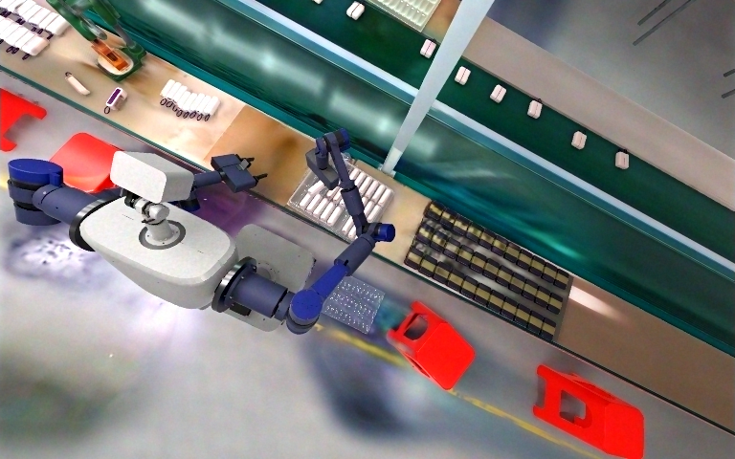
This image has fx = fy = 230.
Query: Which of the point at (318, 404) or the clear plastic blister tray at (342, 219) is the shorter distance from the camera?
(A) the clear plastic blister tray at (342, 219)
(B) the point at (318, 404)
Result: A
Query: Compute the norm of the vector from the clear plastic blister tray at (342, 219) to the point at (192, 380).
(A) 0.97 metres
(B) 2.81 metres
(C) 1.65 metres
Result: C
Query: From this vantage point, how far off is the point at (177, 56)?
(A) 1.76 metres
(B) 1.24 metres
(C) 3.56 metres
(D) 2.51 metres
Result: B
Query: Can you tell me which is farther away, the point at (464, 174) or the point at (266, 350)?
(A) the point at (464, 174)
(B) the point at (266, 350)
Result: B
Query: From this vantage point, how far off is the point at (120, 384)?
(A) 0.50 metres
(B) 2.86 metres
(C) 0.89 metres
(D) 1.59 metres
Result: D
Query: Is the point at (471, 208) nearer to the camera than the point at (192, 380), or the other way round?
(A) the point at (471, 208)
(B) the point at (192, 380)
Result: A
